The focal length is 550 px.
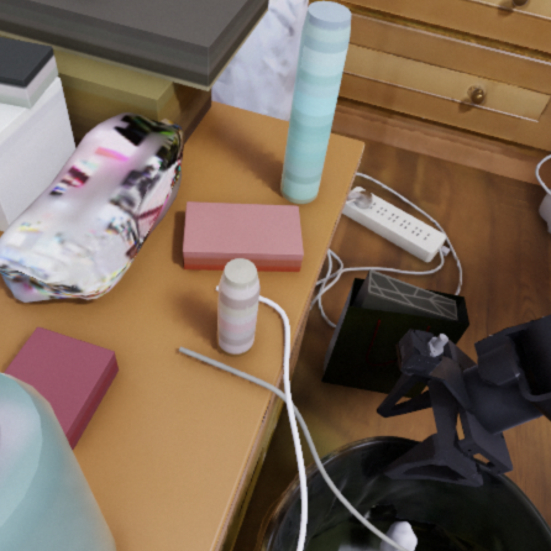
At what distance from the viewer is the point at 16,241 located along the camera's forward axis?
13.32 inches

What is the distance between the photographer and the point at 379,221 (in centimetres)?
107.6

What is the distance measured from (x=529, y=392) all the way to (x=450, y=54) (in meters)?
0.84

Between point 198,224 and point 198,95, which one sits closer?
point 198,224

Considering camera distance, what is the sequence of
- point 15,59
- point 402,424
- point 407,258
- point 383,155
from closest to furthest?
point 15,59 → point 402,424 → point 407,258 → point 383,155

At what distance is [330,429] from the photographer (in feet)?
2.72

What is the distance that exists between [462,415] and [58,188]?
344 mm

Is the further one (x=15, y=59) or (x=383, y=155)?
(x=383, y=155)

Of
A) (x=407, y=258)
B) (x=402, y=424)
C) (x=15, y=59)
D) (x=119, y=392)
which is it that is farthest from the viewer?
(x=407, y=258)

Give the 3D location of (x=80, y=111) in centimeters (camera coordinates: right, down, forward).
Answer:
(-15.3, -12.9, 43.6)

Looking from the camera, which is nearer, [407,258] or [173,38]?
[173,38]

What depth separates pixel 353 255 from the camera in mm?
1056

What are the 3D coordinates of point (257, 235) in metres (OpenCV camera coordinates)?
(-0.013, -0.029, 0.400)

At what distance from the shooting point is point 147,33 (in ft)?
1.30

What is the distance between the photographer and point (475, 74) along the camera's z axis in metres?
1.08

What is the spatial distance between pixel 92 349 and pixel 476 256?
36.03 inches

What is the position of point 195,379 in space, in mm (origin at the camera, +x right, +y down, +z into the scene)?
(-49, 64, 347)

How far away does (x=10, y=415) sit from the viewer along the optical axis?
16.6 cm

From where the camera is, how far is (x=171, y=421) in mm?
329

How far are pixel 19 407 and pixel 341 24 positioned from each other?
0.932ft

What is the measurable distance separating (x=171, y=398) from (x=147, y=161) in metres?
0.16

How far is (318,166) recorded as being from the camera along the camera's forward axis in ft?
1.40

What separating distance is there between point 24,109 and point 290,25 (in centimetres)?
58.0
